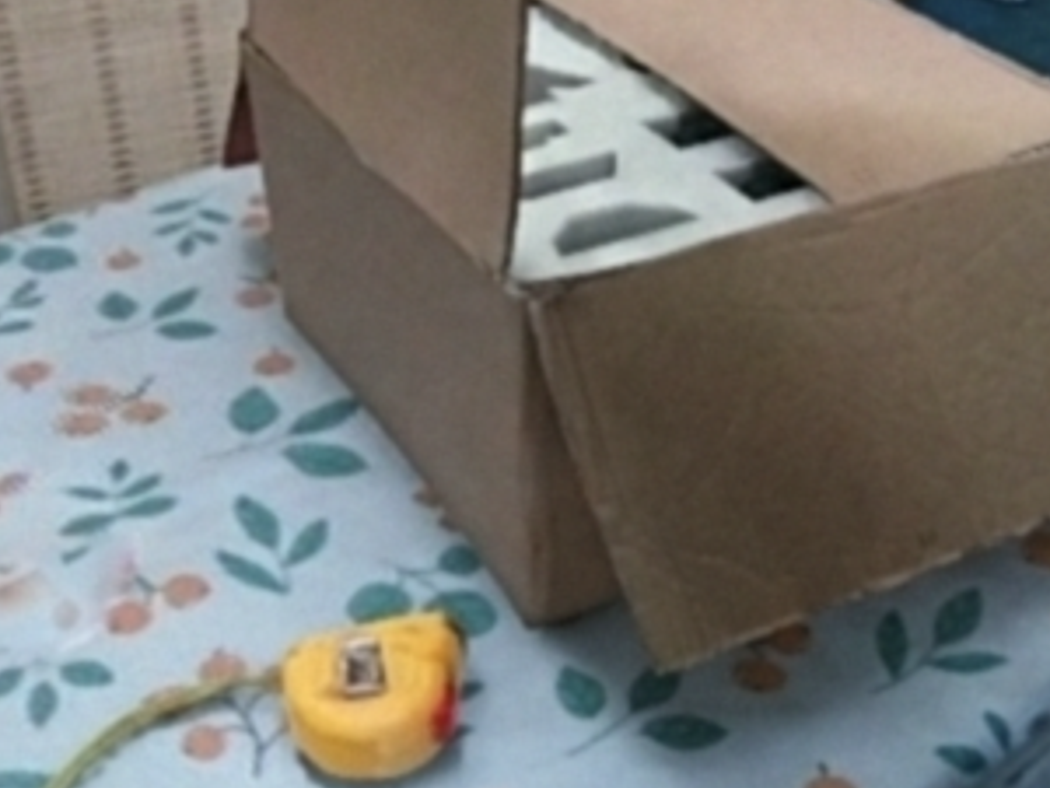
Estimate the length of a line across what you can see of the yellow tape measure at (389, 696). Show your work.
Actual span ≈ 7.4 cm
Endpoints: (287, 714), (461, 685)
Span in pixels = √((461 - 287)² + (714 - 685)²) = 176 px
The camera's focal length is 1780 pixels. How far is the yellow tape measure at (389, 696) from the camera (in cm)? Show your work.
Distance from the camera = focal length · actual span / span in pixels = 1780 · 7.4 / 176 = 74.8 cm
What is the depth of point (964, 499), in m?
0.78
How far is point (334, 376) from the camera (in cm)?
98.6
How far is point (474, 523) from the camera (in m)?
0.84
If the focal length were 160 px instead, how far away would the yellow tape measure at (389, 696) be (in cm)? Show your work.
Distance from the camera = focal length · actual span / span in pixels = 160 · 7.4 / 176 = 6.7 cm
